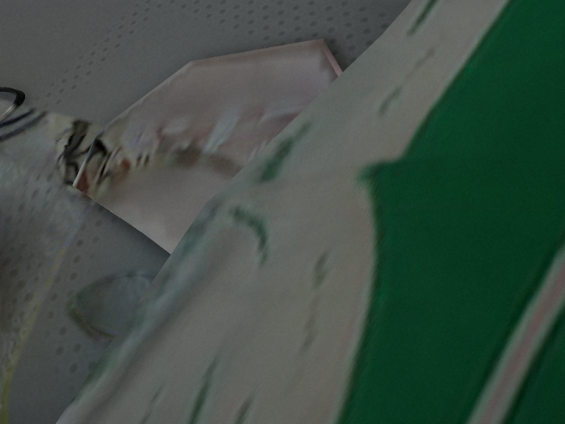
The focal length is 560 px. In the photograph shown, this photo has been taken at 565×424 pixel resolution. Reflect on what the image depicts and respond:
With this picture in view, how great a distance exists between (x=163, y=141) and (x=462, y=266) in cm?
18.4

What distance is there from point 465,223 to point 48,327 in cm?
19.1

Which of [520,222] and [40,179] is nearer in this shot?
[520,222]

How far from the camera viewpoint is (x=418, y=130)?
152 mm

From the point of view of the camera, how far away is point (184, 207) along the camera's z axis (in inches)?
9.59

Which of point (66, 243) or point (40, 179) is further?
point (40, 179)

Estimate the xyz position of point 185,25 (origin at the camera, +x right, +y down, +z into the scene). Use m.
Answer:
(-0.058, -0.111, 0.331)

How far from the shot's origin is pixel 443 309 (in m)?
0.12

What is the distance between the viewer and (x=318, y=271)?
0.14 metres

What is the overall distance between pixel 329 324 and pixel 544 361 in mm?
44

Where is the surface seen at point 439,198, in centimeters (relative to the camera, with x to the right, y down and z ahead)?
(3.9, -0.3, 13.7)

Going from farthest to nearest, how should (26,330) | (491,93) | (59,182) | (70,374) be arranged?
(59,182) > (26,330) > (70,374) > (491,93)

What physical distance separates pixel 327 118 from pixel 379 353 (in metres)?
0.07

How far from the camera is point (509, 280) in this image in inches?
4.45

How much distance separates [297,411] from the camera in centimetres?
10.9

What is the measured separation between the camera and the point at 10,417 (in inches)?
8.91

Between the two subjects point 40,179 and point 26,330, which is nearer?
point 26,330

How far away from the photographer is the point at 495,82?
0.492ft

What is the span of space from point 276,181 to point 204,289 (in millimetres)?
35

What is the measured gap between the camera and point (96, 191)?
270mm

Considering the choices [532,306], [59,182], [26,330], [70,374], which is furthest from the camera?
[59,182]

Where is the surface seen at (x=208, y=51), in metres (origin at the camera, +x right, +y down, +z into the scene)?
(-0.041, -0.089, 0.310)

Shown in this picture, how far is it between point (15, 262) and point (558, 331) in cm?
25.0
